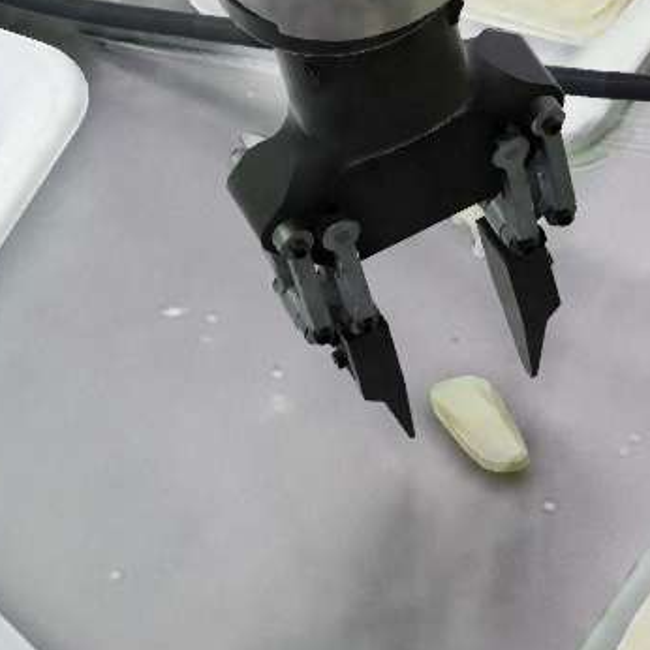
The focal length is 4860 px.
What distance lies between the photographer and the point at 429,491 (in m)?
1.41

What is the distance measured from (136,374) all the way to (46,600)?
8.2 centimetres

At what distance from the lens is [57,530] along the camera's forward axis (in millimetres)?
1412

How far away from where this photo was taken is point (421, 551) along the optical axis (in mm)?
1398

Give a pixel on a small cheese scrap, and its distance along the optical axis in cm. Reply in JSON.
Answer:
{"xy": [472, 423], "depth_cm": 141.4}

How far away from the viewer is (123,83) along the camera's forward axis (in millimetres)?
1510

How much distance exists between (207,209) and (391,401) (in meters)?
0.12

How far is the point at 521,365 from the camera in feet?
4.71

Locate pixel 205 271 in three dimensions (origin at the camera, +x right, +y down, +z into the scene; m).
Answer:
(-0.036, -0.016, 1.464)

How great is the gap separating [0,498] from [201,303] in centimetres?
8.9

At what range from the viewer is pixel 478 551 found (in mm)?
1397

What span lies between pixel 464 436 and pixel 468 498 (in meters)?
0.02

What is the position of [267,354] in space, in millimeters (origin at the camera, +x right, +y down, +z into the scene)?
(-17, 9, 1444)

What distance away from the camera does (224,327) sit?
1451mm

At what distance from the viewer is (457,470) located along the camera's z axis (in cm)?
141.4
